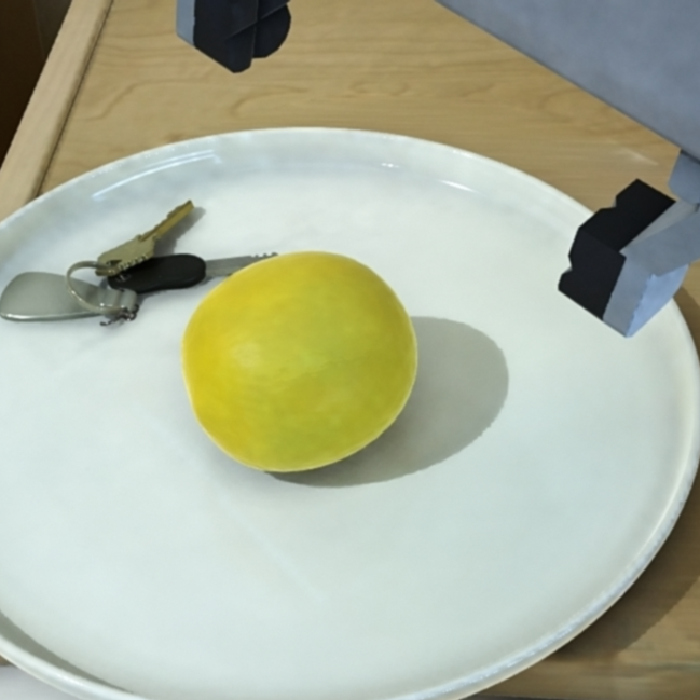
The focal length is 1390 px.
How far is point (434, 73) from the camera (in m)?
0.61
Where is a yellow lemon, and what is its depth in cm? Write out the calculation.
Pixel: (268, 398)
Opposite edges: (188, 397), (411, 323)
Apparent span = sqrt((411 - 188)^2 + (397 - 323)^2) = 235 px
Real span ≈ 7.2 cm
Distance = focal length * real span / apparent span = 1390 * 7.2 / 235 = 42.6 cm
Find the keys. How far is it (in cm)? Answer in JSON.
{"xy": [42, 296], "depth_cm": 50.4}
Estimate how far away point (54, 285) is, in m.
0.51
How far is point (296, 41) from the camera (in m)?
0.64
